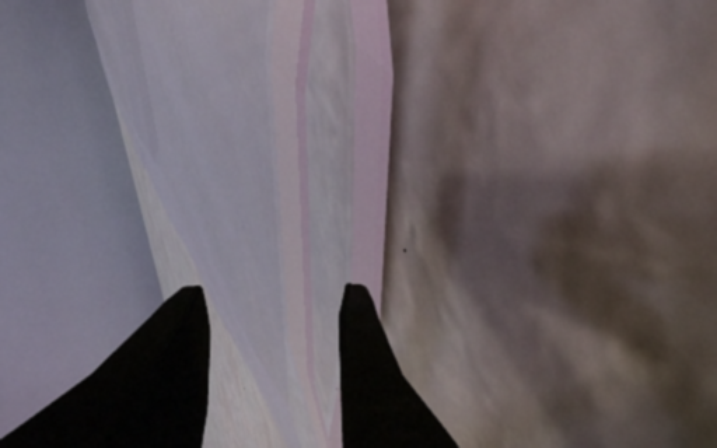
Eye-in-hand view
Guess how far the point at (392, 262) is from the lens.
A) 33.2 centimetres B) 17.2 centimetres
B) 17.2 centimetres
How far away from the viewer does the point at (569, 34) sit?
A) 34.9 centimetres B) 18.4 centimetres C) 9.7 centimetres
C) 9.7 centimetres
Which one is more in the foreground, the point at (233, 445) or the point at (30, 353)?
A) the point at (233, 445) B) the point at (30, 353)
A) the point at (233, 445)
